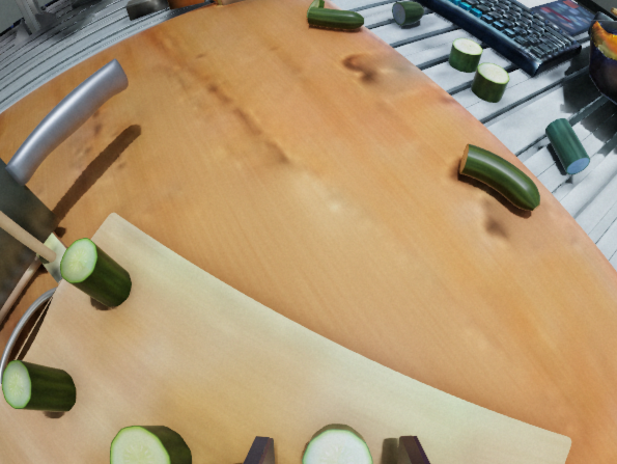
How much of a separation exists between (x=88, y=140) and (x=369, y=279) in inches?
11.17

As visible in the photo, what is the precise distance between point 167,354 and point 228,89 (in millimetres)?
233

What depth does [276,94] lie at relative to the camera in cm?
30.0

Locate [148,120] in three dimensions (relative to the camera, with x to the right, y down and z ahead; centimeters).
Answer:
(-14.7, -9.9, 29.7)

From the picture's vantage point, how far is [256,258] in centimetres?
22.7

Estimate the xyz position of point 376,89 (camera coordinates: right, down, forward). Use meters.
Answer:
(0.059, -0.125, 0.296)

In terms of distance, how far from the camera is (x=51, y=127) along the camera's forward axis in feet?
0.658

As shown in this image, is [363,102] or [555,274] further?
[363,102]

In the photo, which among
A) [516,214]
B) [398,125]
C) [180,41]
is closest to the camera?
[516,214]

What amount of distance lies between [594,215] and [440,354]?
18.2cm

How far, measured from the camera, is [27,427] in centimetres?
16.1

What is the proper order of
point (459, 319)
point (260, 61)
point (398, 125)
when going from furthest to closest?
point (260, 61) > point (398, 125) > point (459, 319)

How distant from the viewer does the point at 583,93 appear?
299 mm

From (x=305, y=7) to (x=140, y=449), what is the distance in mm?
450

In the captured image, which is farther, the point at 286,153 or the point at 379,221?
the point at 286,153

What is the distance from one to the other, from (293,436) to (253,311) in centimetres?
7.1

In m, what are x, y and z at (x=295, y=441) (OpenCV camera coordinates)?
(-0.008, 0.105, 0.160)

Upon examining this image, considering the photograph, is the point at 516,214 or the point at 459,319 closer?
the point at 459,319

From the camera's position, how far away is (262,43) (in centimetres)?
34.3

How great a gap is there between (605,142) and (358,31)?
28.7cm

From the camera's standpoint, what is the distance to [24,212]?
20.8 centimetres

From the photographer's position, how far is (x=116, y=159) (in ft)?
0.912

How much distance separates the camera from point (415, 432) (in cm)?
15.8
